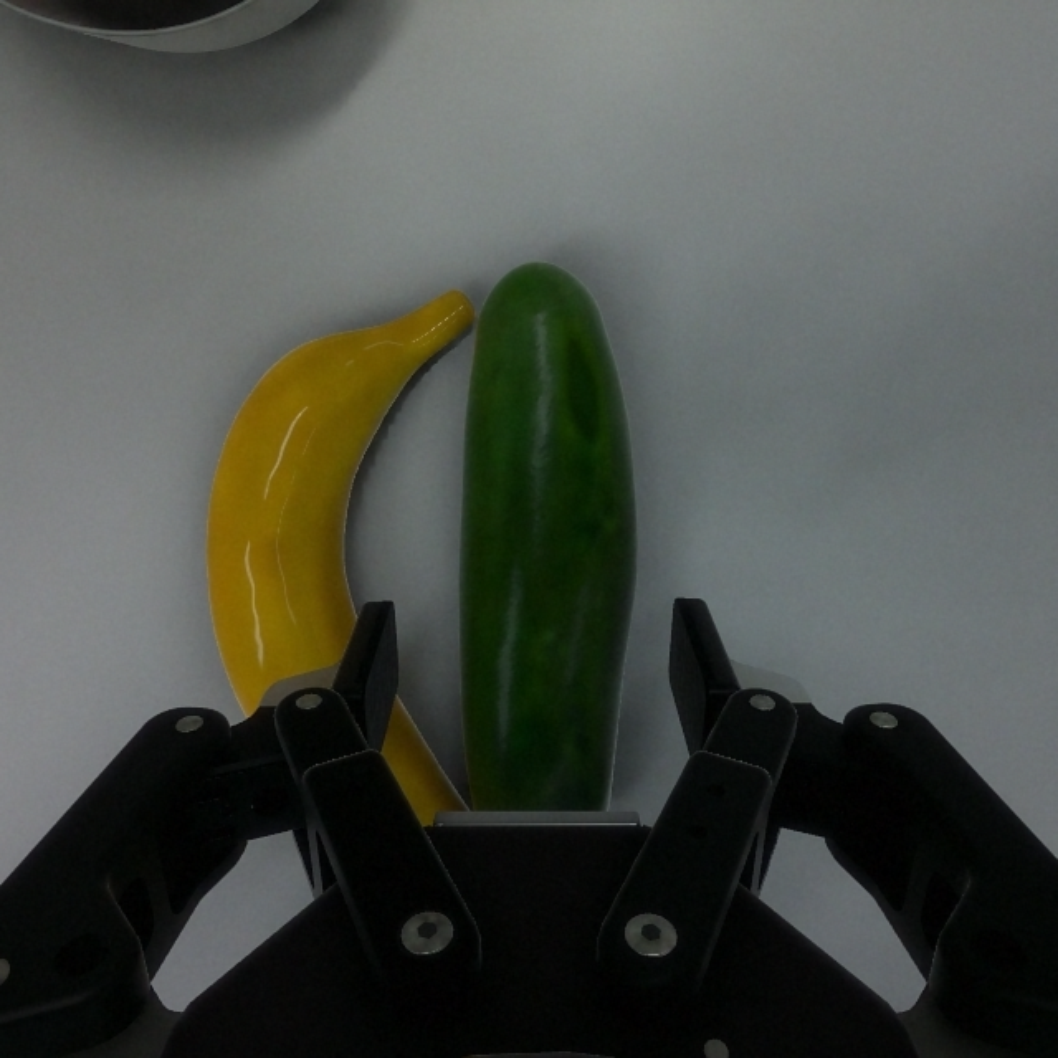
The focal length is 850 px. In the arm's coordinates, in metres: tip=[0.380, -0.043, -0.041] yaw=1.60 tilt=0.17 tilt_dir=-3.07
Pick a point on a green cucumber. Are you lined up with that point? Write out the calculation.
Green cucumber: at (533, 518)
Spot straight below the gripper: (534, 605)
Error right in the image ≈ 0.001 m
Error up in the image ≈ 0.022 m
Image right, in the arm's axes = (cos(yaw), sin(yaw)) = (cos(1.60), sin(1.60)) = (-0.029, 1.000)
Image up, in the arm's axes = (-sin(yaw), cos(yaw)) = (-1.000, -0.029)
Move = error right × image right + error up × image up = 0.001 × (-0.029, 1.000) + 0.022 × (-1.000, -0.029) = (-0.022, 0.000) m
New position = tip + move = (0.380, -0.043) + (-0.022, 0.000) = (0.358, -0.043) m
Distance to move = √((-0.022)² + 0.000²) = 0.022 m
Lined up (within 0.02 m)? 0.022 ≥ 0.02, so no
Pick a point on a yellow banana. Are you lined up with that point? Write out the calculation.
Yellow banana: at (306, 622)
Spot straight below the gripper: (534, 605)
Error right in the image ≈ -0.059 m
Error up in the image ≈ -0.008 m
Image right, in the arm's axes = (cos(yaw), sin(yaw)) = (cos(1.60), sin(1.60)) = (-0.029, 1.000)
Image up, in the arm's axes = (-sin(yaw), cos(yaw)) = (-1.000, -0.029)
Move = error right × image right + error up × image up = -0.059 × (-0.029, 1.000) + (-0.008) × (-1.000, -0.029) = (0.010, -0.059) m
New position = tip + move = (0.380, -0.043) + (0.010, -0.059) = (0.390, -0.102) m
Distance to move = √(0.010² + (-0.059)²) = 0.060 m
Lined up (within 0.02 m)? 0.060 ≥ 0.02, so no
